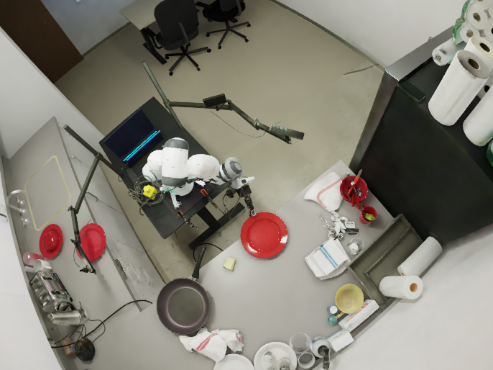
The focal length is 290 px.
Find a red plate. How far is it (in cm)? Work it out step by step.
Position in the image: (259, 239)
Endpoints: (240, 235), (287, 235)
Span in pixels = 287 - 240 = 47 px
Actual span: about 25.8 cm
Distance from the camera = focal length * actual span / span in pixels = 290 * 25.8 / 47 = 159.2 cm
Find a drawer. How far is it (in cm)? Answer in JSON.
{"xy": [141, 285], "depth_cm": 188.7}
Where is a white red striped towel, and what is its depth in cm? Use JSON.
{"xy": [322, 191], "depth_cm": 156.6}
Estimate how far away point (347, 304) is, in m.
1.369
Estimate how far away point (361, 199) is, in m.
1.479
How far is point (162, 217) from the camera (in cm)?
183.1
